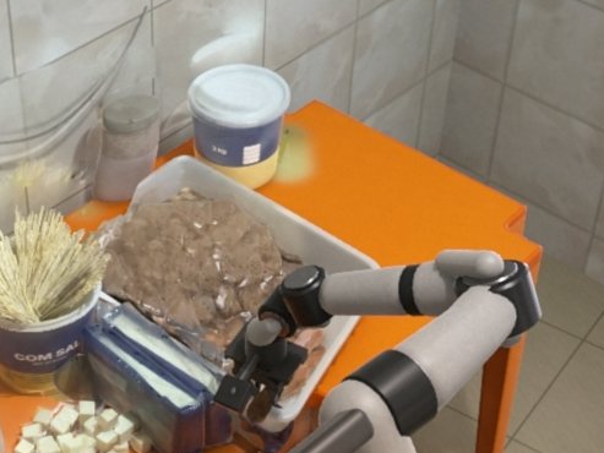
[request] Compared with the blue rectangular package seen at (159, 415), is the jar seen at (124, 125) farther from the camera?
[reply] yes
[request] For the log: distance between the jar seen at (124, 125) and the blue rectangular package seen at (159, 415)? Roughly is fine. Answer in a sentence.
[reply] I get 0.6 m.
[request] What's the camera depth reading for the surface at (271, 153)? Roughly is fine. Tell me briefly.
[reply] Close to 2.4 m.
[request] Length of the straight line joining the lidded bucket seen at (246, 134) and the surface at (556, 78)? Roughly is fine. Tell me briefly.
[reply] About 1.1 m apart.
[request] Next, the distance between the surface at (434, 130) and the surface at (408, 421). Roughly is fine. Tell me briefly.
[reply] About 2.2 m apart.
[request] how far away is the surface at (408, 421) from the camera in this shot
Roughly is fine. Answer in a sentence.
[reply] I'd say 1.4 m.
